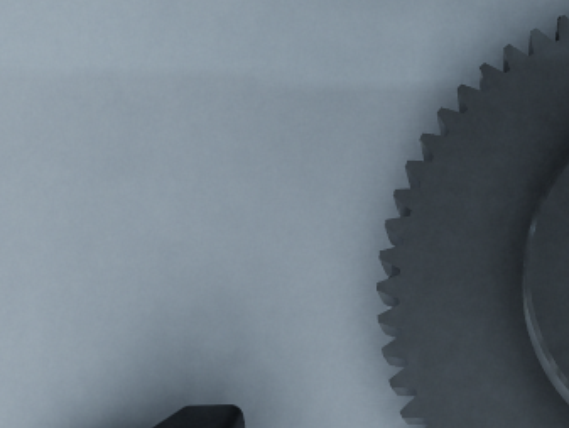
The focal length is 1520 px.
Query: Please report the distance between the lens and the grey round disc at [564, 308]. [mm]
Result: Approximately 139 mm
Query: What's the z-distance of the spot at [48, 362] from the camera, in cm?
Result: Approximately 16.6 cm
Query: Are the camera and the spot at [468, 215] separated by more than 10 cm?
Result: Yep
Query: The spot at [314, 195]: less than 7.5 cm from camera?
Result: Nope
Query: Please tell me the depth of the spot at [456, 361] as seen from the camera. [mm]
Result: Approximately 150 mm
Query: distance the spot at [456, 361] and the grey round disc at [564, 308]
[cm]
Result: Approximately 1.5 cm
